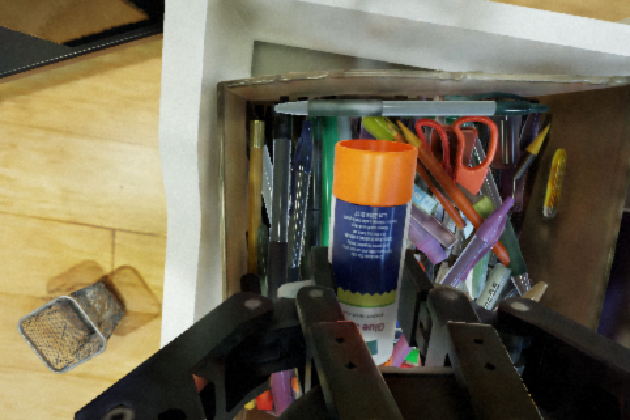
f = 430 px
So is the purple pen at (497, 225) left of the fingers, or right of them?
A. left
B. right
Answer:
B
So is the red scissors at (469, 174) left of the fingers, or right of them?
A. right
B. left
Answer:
A
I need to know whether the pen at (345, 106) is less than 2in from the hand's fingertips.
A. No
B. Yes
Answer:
A
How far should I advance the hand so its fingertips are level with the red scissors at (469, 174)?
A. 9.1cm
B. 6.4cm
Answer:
A
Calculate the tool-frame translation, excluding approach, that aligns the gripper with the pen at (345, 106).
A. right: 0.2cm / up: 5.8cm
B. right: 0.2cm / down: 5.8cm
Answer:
A
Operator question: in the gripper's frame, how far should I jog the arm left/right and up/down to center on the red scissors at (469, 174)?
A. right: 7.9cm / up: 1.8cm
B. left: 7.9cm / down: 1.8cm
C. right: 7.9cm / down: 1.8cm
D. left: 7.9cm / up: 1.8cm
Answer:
A
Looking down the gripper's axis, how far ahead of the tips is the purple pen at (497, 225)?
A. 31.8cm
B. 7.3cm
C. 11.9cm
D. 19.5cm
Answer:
B
